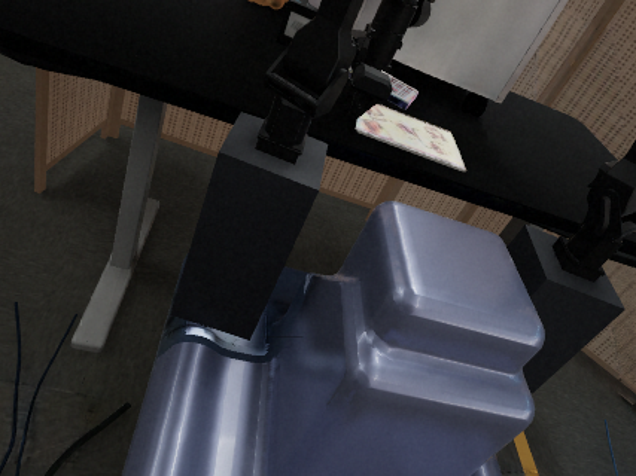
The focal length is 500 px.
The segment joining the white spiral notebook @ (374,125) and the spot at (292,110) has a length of 27 cm.
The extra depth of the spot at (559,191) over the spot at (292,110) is 36 cm.
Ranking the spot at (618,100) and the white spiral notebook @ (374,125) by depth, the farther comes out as the spot at (618,100).
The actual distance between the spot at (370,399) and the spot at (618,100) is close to 157 cm.
